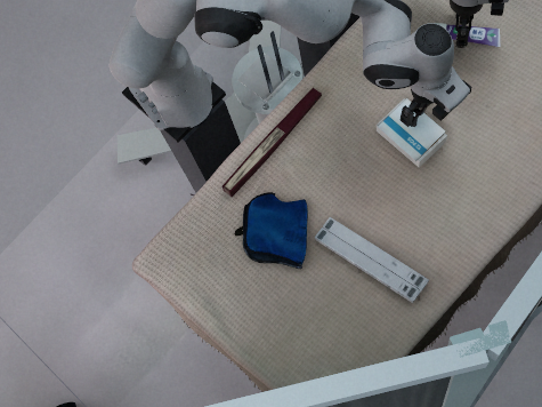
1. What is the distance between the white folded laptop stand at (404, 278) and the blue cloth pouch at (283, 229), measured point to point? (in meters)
0.3 metres.
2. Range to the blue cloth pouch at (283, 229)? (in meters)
2.0 metres.
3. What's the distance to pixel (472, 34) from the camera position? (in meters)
2.1 metres.
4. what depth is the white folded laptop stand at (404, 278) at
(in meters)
2.0 metres.
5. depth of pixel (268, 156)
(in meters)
2.1 metres.
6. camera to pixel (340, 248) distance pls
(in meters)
2.0 metres.
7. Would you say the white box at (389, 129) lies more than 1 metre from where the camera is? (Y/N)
Y.
